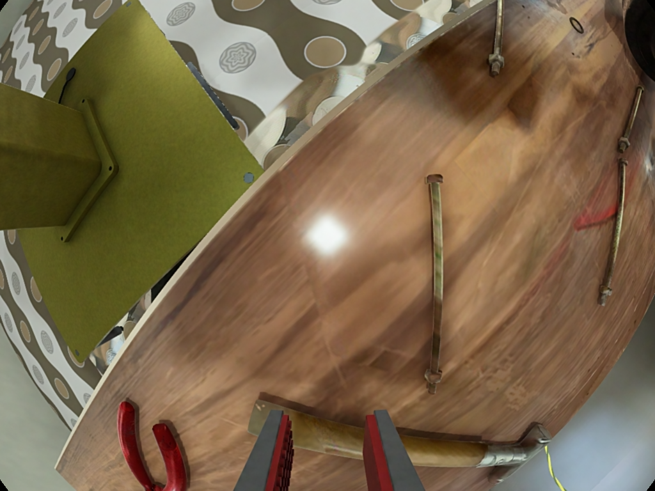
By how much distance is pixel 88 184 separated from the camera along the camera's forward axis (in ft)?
0.941

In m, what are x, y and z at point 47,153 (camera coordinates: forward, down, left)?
(0.189, -0.106, 0.323)

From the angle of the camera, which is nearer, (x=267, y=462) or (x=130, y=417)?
(x=267, y=462)

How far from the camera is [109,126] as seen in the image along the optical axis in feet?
0.979

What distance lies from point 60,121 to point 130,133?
0.117 m

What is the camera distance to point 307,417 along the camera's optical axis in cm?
13.5

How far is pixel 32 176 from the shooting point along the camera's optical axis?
0.601ft

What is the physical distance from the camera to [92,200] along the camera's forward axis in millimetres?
300

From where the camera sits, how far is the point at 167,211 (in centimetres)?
30.9

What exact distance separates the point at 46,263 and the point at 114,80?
345 millimetres

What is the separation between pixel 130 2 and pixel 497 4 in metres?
0.581

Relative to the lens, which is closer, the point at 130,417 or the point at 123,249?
the point at 130,417

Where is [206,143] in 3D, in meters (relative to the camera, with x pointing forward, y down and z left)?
(0.300, -0.124, 0.148)

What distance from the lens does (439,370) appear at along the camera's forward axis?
0.137 m

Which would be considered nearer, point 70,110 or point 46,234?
point 70,110

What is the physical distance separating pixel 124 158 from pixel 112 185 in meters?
0.041

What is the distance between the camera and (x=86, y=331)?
12.96 inches
